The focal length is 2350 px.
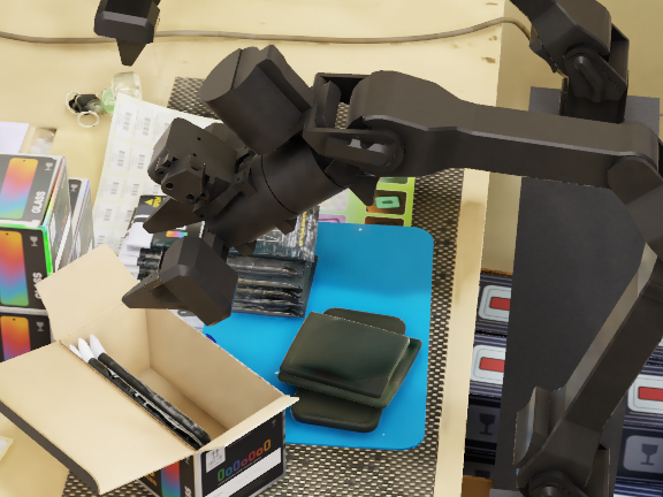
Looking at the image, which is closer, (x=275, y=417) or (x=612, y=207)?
(x=275, y=417)

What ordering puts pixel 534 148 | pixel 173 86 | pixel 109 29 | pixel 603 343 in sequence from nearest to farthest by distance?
pixel 534 148, pixel 603 343, pixel 109 29, pixel 173 86

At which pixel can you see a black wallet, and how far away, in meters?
[318, 361], 2.152 meters

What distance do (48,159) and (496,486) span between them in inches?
33.91

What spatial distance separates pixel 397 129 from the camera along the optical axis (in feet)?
5.630

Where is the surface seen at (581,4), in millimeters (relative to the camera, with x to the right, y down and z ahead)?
(256, -250, 2408)

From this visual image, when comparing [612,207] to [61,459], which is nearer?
[61,459]

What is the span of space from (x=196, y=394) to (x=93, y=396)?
150mm

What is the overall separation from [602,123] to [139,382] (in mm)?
516

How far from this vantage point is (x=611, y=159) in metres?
1.725

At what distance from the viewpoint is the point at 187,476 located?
6.541 feet

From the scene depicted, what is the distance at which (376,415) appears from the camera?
83.59 inches

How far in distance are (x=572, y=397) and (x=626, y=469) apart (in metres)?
1.010

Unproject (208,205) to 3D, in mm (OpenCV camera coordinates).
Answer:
(-93, -33, 1784)

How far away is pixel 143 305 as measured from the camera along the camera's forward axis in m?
1.828

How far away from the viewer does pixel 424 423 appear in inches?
83.95

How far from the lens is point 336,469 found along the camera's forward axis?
6.849ft

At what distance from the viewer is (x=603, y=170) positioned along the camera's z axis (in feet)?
5.683
